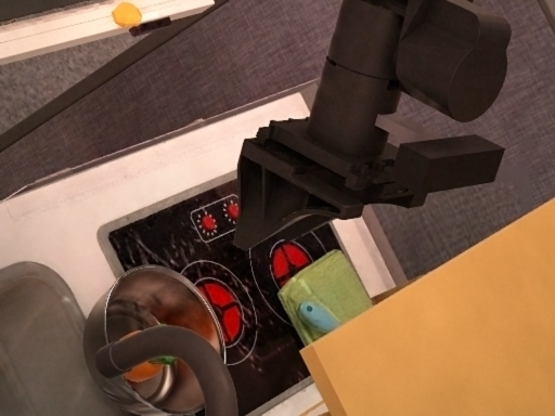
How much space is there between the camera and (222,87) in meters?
1.634

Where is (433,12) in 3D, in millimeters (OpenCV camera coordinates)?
(101, -126, 1001)

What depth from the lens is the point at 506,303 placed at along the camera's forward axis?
0.810 m

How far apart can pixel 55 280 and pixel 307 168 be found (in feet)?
0.759

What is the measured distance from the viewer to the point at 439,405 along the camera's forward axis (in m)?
0.738

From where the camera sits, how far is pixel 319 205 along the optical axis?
106.2 cm

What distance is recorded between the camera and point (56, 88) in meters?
2.165

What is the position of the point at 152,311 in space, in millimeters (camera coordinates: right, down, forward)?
(-99, 82, 1221)

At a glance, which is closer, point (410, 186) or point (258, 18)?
point (410, 186)

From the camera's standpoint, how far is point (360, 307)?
1404mm

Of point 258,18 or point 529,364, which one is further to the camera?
point 258,18

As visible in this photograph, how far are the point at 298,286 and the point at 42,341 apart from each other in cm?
26.5

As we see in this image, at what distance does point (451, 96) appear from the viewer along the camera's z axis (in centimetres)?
98.5

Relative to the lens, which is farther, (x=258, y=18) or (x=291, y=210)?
(x=258, y=18)

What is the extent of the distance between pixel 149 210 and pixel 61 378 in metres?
0.166

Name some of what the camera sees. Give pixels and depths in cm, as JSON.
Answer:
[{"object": "utensil", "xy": [326, 325], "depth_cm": 134.5}]

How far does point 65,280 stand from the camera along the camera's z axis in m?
1.184

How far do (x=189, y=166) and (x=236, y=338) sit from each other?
0.513 ft
